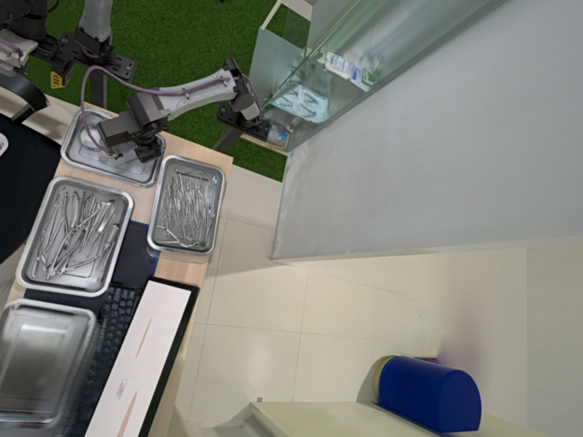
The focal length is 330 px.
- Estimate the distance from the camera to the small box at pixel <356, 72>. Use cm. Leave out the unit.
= 146.2
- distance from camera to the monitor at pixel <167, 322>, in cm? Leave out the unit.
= 77.2
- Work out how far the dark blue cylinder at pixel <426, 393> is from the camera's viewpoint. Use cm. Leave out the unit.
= 194.2
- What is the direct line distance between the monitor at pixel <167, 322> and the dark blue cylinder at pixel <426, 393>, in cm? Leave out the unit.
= 177.5
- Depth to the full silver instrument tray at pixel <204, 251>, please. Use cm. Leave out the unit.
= 110.5
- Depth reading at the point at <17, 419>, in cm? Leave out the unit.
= 81.2
